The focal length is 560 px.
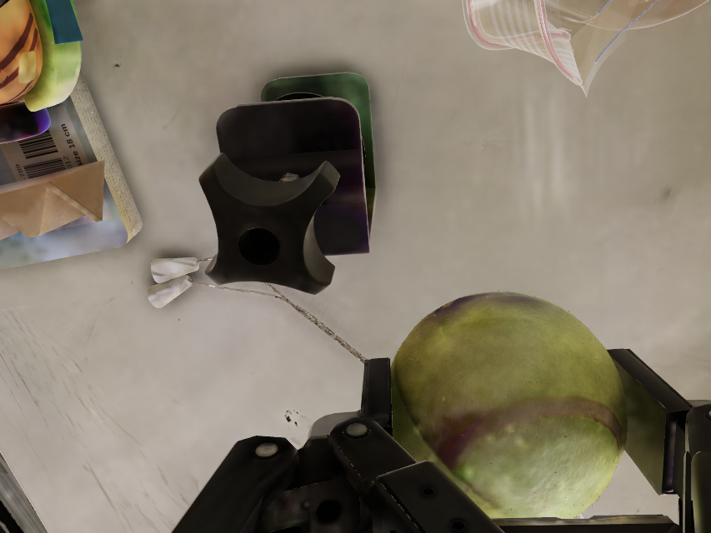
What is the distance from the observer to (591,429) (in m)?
0.125

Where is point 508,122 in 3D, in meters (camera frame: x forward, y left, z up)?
(0.241, -0.066, 0.062)

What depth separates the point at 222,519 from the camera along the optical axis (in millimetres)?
93

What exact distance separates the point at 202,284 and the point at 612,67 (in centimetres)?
20.8

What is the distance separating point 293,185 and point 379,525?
0.085 meters

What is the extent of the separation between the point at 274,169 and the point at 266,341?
0.139 m

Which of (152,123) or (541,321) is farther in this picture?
(152,123)

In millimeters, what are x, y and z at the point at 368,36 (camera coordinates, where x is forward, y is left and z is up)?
(230, -5, 94)

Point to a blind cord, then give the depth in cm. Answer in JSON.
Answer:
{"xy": [156, 294], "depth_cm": 27.7}

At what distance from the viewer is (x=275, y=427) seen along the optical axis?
0.323 m

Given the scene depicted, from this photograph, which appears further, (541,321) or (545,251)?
(545,251)

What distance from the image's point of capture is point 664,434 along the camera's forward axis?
12.2cm

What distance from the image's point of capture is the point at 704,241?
25.8cm

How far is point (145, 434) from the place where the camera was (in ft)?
1.089

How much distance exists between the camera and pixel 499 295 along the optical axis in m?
0.148

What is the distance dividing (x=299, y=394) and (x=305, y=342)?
0.034 m

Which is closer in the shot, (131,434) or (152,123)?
(152,123)

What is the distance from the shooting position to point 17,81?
0.625ft
